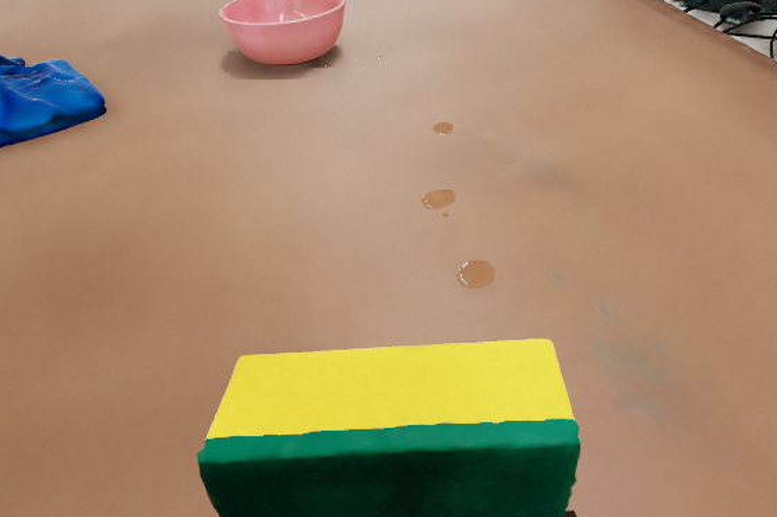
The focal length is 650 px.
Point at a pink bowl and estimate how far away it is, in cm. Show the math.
Position in the image: (264, 34)
Edges: (225, 26), (341, 26)
Size in pixels = 341 - 225 = 116 px
Actual size ~ 12.1 cm
Distance = focal length * actual size / size in pixels = 650 * 12.1 / 116 = 67.8 cm
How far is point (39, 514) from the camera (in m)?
0.289
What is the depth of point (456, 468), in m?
0.116
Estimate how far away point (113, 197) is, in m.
0.508
